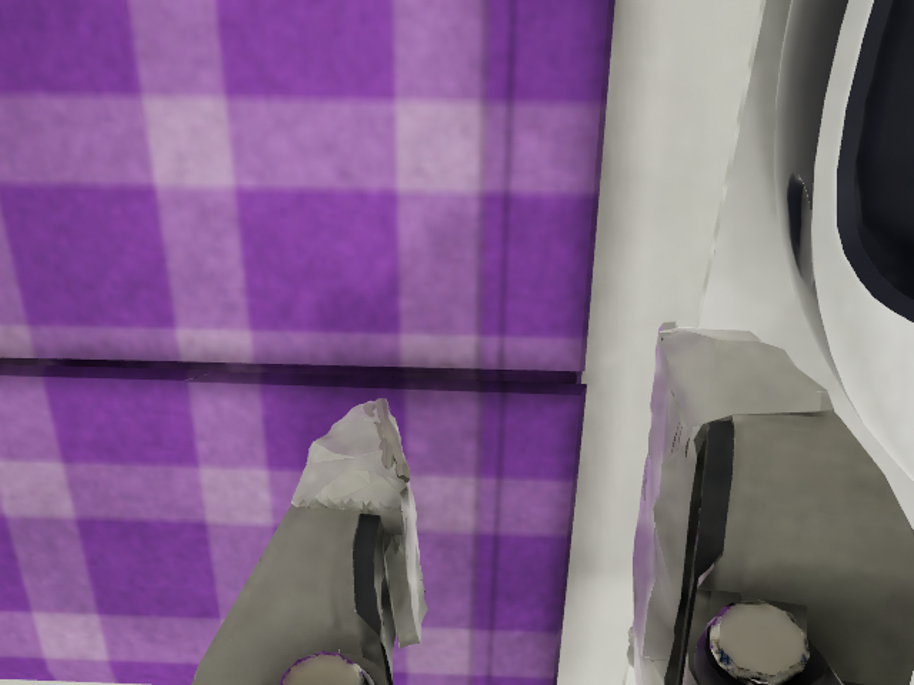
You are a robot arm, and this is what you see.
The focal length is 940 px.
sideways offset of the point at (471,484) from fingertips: 7 millimetres to the left.
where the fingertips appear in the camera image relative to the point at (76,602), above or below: Above.
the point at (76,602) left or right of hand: Left.
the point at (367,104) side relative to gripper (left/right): Left.
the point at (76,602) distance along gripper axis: 22 millimetres.
